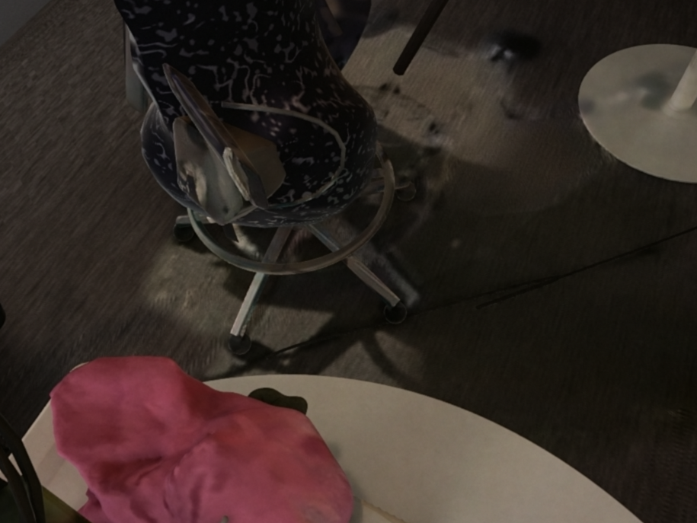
1. distance from camera to the tall chair at pixel <398, 309> (feet)? Just the number.
5.1
2. What's the depth to point <520, 126> (feet)? Just the number.
6.3
3. Camera distance of point <80, 406> (feet)? Just the number.
1.5
